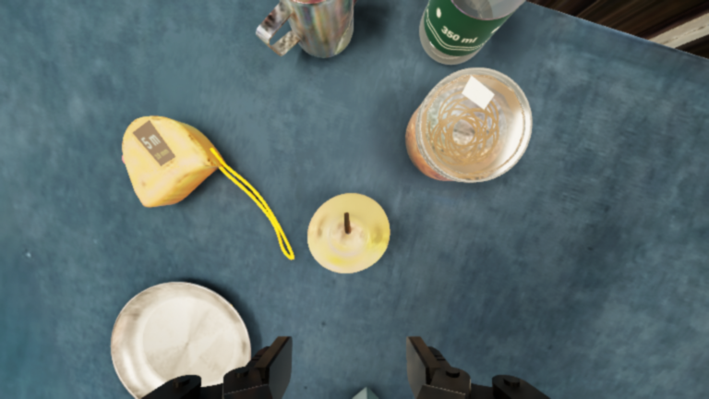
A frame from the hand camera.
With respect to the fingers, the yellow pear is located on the left.
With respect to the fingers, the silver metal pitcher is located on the left.
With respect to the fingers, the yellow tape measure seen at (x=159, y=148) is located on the left.
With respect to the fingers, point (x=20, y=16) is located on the left.
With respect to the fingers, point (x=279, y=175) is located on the left.
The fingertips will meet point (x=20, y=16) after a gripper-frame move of 0.31m left, 0.27m up and 0.07m forward.
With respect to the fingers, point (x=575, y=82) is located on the right.
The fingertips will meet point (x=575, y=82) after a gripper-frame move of 0.21m right, 0.21m up and 0.08m forward.
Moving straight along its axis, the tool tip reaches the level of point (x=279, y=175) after 0.11m.
